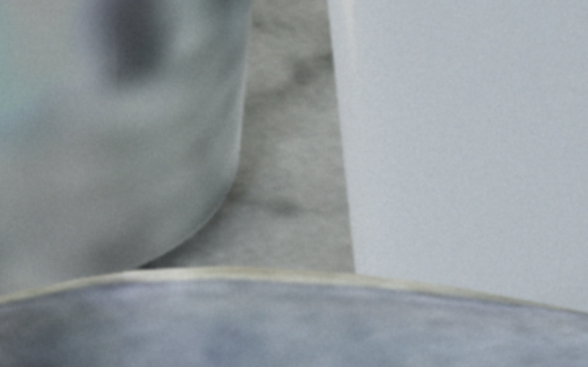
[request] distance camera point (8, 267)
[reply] ~40.7 centimetres
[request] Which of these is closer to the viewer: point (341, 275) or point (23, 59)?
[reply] point (341, 275)
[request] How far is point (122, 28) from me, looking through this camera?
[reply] ~39.0 centimetres
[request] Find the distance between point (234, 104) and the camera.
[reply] ~42.1 centimetres
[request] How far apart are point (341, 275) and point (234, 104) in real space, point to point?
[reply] ~13.9 centimetres
